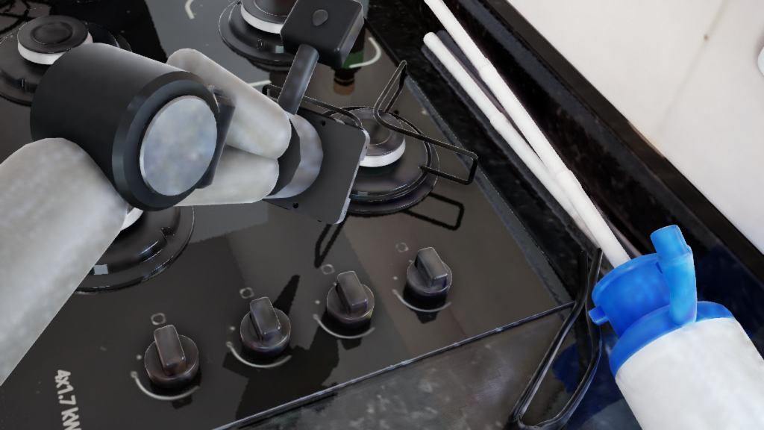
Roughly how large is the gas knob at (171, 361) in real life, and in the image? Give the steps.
Real size ≈ 4.5 cm
Edges: (171, 324), (171, 388)
Apparent size = 388 − 324 = 64 px
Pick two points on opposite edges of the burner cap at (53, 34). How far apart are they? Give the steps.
Real size ≈ 6.7 cm
Edges: (17, 34), (87, 34)
Apparent size = 87 − 17 = 70 px
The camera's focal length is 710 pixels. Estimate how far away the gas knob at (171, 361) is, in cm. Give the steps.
Distance from the camera = focal length × real size / apparent size = 710 × 4.5 / 64 = 49.9 cm
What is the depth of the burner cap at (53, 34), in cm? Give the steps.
Distance from the camera = focal length × real size / apparent size = 710 × 6.7 / 70 = 68.0 cm
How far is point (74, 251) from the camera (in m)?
0.284
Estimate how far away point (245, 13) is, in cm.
79.9
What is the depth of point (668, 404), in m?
0.471
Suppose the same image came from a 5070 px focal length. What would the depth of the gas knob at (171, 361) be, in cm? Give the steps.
Distance from the camera = focal length × real size / apparent size = 5070 × 4.5 / 64 = 356.5 cm
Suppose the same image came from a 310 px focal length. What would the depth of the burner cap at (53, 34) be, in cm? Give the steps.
Distance from the camera = focal length × real size / apparent size = 310 × 6.7 / 70 = 29.7 cm
